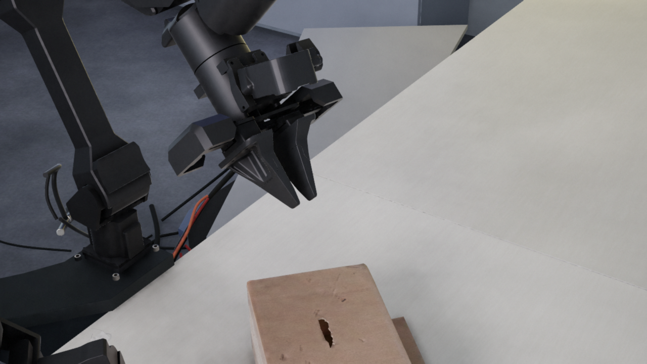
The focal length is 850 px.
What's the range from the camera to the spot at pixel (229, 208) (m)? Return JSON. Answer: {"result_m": 1.84}
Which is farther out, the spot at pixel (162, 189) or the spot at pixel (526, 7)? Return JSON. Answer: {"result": "spot at pixel (162, 189)"}
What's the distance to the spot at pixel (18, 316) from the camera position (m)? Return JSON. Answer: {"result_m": 1.01}
